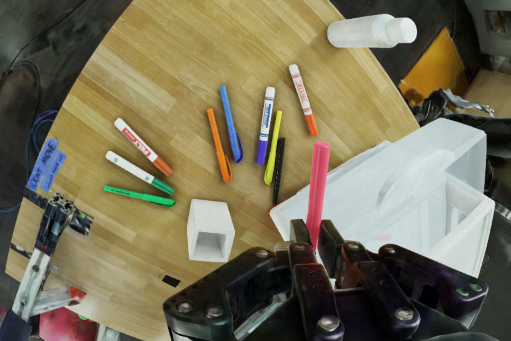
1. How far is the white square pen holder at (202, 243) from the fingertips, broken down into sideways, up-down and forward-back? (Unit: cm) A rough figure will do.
left 14, then down 15, then forward 26
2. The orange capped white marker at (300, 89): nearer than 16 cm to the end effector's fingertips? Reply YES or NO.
NO.
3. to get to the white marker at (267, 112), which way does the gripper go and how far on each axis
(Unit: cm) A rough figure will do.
left 2, then up 8, then forward 30
